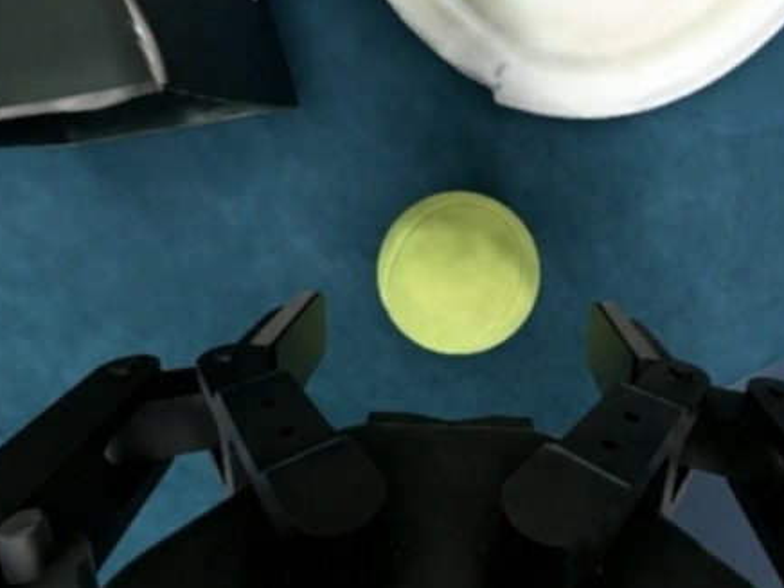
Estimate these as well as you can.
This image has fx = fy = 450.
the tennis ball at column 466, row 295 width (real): 6.2 cm
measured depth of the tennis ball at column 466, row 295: 15.6 cm
